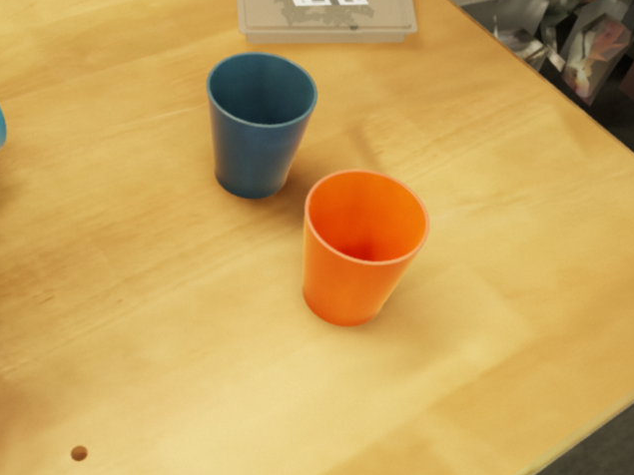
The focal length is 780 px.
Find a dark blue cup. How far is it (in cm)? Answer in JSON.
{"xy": [273, 127], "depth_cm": 51.9}
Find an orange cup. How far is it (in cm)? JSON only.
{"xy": [351, 280], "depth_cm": 47.7}
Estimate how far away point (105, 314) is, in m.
0.516
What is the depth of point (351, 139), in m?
0.643
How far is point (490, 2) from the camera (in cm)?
146.8
